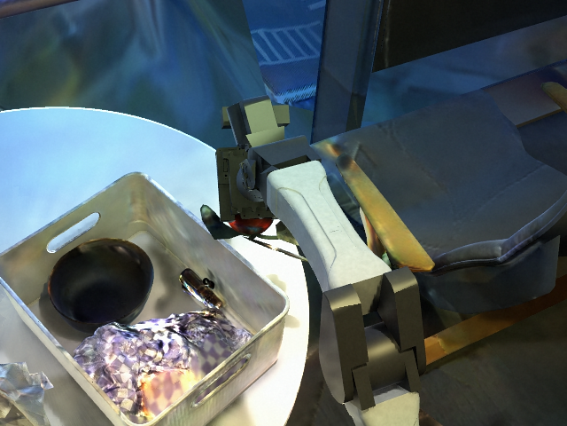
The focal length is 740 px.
Measured from the camera, the black bowl at [120, 284] is 1.29 m away.
The scene depth at the spot at pixel [454, 11] is 2.14 m.
The depth of the small shiny brown cylinder at [204, 292] is 1.26 m.
In the depth comparison of the spot at pixel [229, 122] and the spot at pixel [198, 226], the closer one is the spot at pixel [229, 122].
The distance between the lens and the spot at pixel [240, 134] is 0.92 m.
The scene depth at the spot at pixel [153, 288] is 1.29 m.
Of the two, the spot at pixel [447, 49] and the spot at pixel [445, 342], the one nearest the camera is the spot at pixel [445, 342].
